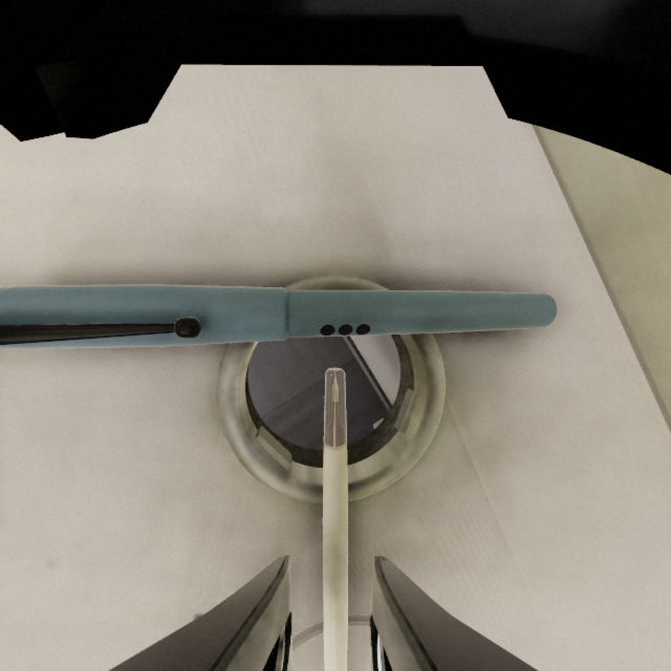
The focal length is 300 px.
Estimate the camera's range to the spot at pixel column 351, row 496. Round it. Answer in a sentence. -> The estimated depth of the spot at pixel column 351, row 496 from the camera is 0.09 m.
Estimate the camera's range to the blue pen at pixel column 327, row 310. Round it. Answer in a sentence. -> The estimated depth of the blue pen at pixel column 327, row 310 from the camera is 0.07 m.
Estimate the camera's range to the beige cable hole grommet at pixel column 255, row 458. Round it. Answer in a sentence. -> The estimated depth of the beige cable hole grommet at pixel column 255, row 458 from the camera is 0.09 m.
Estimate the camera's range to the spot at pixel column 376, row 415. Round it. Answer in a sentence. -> The estimated depth of the spot at pixel column 376, row 415 from the camera is 0.89 m.
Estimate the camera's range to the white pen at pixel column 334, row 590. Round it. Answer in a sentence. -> The estimated depth of the white pen at pixel column 334, row 590 from the camera is 0.08 m.
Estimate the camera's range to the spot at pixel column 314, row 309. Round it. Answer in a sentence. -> The estimated depth of the spot at pixel column 314, row 309 from the camera is 0.07 m.
